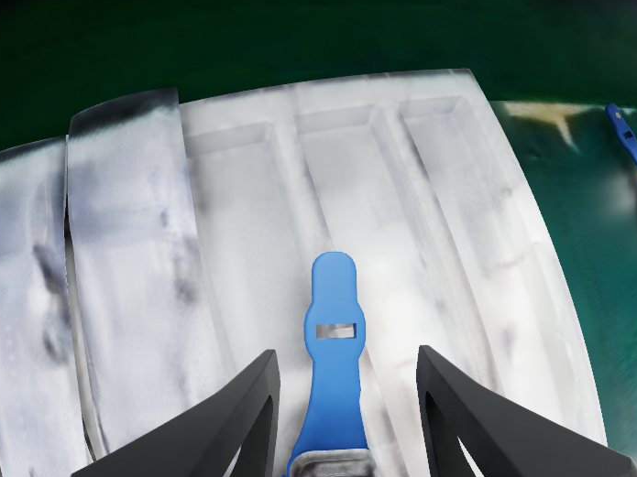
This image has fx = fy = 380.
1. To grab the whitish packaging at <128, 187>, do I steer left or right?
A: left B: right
A
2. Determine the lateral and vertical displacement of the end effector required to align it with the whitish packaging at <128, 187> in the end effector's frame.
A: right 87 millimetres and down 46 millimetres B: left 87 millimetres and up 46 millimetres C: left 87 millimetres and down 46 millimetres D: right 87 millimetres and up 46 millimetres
B
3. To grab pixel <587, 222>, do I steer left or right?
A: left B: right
B
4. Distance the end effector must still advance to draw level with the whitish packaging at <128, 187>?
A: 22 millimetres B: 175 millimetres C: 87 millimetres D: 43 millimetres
D
